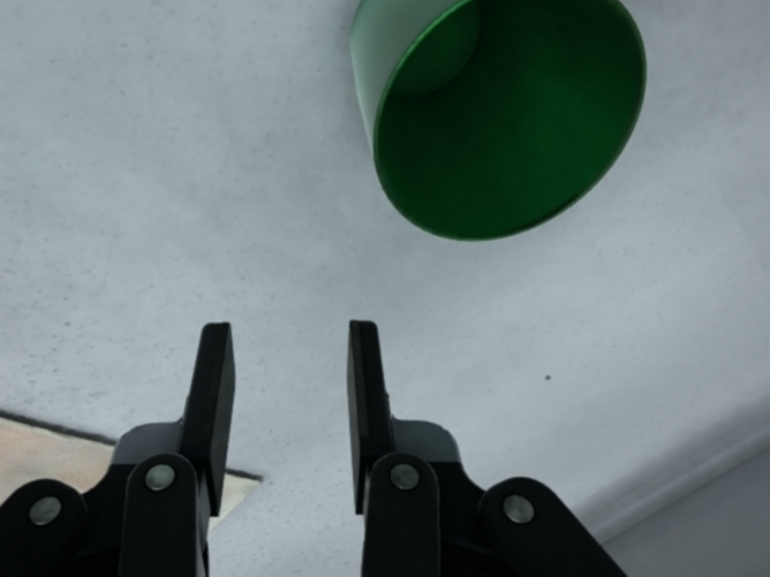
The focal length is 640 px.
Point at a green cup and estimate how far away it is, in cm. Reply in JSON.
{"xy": [436, 81], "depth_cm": 25.1}
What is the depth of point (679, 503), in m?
0.468
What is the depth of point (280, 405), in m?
0.350
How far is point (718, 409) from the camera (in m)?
0.435
